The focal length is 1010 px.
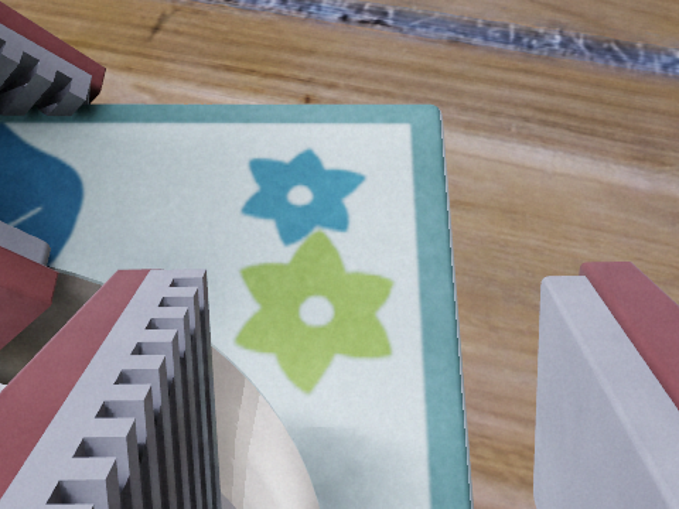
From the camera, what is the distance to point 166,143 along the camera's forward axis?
0.111 m

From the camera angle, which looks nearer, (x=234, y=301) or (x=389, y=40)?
(x=234, y=301)

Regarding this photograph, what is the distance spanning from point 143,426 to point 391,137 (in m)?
0.066

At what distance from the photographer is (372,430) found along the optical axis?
9.0 centimetres

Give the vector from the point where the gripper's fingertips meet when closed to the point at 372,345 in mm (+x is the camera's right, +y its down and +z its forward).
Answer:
(1, -2, 20)

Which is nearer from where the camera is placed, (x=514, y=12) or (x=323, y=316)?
(x=323, y=316)

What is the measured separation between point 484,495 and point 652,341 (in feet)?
1.120

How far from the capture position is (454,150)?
1.619ft

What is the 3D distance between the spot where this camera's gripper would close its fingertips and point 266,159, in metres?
0.041

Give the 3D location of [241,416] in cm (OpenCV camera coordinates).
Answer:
(-1.0, 1.6, 10.0)

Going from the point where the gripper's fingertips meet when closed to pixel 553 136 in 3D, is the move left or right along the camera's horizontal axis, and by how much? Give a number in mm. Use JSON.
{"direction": "right", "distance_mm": 102}

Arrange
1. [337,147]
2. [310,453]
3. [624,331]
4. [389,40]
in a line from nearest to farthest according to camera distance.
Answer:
[624,331], [310,453], [337,147], [389,40]

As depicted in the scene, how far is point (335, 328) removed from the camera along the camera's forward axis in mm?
97

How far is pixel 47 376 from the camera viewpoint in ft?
0.180

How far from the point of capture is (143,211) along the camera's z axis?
10.5 cm

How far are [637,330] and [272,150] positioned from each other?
0.192 feet

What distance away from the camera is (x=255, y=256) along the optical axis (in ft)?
0.334

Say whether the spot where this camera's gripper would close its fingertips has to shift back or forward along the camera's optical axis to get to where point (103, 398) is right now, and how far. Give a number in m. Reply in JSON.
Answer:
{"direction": "back", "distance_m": 0.024}

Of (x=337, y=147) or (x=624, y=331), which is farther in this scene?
(x=337, y=147)

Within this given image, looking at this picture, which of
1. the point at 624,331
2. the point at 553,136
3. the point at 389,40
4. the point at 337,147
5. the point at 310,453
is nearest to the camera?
the point at 624,331

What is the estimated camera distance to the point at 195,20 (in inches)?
21.95

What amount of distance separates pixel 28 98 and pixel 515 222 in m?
0.372

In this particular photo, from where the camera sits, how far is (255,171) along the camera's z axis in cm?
10.9

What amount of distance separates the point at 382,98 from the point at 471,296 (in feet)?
0.421

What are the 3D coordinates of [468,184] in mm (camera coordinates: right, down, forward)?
(61, -33, 480)

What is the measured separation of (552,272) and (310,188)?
35.4 cm

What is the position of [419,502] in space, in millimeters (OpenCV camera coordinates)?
(7, 21, 86)
